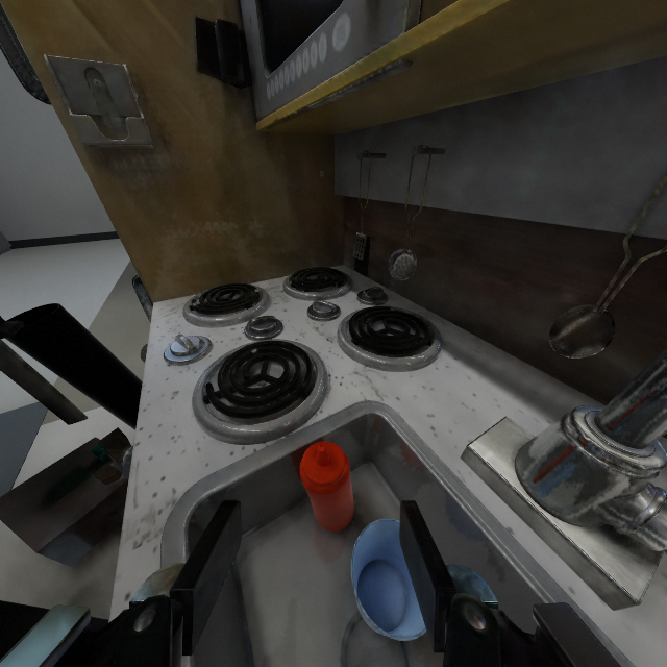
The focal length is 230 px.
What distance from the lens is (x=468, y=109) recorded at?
8.91 inches

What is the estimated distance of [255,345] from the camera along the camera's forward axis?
272mm

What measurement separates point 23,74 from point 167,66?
0.503 feet

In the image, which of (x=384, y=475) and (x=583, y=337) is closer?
(x=583, y=337)

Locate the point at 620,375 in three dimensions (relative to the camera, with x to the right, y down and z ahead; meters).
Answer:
(0.253, 0.037, 0.206)

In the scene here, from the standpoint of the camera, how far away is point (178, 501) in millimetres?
159

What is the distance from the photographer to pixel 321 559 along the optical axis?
185mm

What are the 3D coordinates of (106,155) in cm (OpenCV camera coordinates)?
(-28.9, -22.6, 29.8)

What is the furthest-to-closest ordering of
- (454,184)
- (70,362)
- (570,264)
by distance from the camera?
1. (70,362)
2. (454,184)
3. (570,264)

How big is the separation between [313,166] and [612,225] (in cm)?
41.1

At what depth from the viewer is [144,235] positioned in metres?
0.353

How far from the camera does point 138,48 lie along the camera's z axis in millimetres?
270

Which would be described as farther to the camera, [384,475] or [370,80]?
[384,475]

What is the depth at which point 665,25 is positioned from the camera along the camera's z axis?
0.105m

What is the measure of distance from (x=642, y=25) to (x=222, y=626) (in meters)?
0.371

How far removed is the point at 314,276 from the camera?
0.476m

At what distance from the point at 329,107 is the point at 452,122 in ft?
0.417
